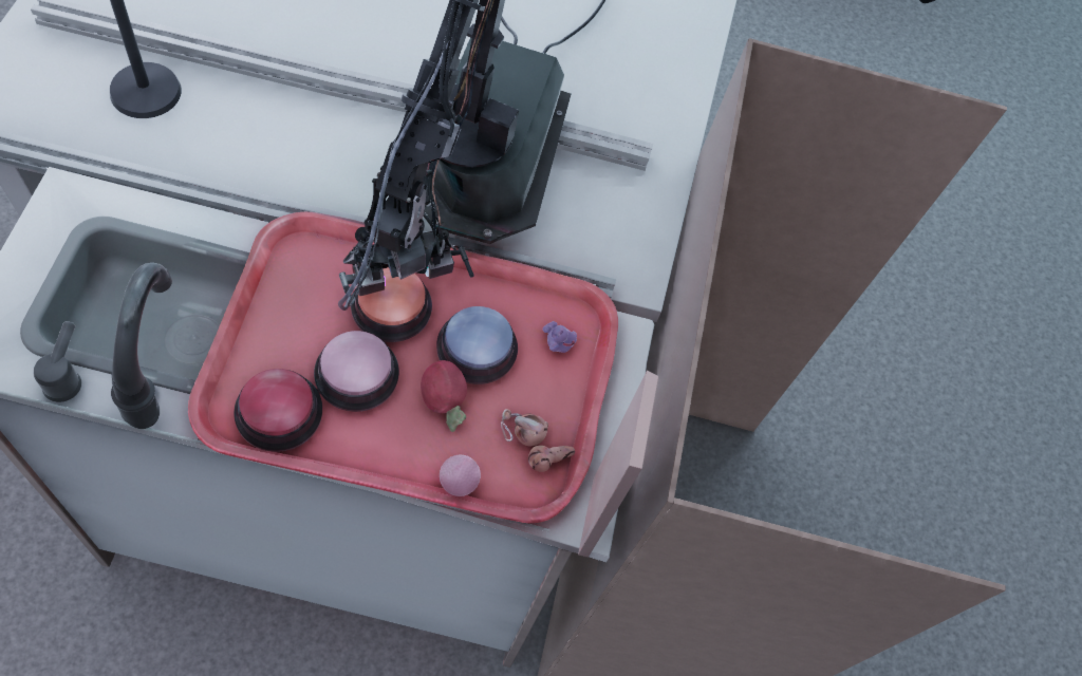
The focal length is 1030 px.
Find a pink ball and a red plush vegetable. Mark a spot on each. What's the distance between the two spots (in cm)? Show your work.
Pink ball: pixel (454, 474), depth ≈ 103.3 cm
Red plush vegetable: pixel (452, 388), depth ≈ 107.3 cm
Gap across the image ≈ 8.5 cm
Depth gap = 107.3 - 103.3 = 4.0 cm
Distance = √(gap across the image² + depth gap²) = √(8.5² + 4.0²) = 9.4 cm
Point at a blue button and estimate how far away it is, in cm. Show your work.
Position in the image: (478, 340)
Edge pixels: (449, 319), (510, 370)
Apparent span = √((510 - 449)² + (370 - 319)²) = 80 px
Real span ≈ 8.7 cm
Depth = focal length × real span / apparent span = 1030 × 8.7 / 80 = 112.0 cm
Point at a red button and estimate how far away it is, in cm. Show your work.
Position in the image: (281, 423)
Edge pixels: (240, 391), (316, 430)
Apparent span = √((316 - 240)² + (430 - 391)²) = 85 px
Real span ≈ 8.6 cm
Depth = focal length × real span / apparent span = 1030 × 8.6 / 85 = 104.2 cm
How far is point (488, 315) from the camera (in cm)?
112.5
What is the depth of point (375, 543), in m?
1.28
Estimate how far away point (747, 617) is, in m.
1.11
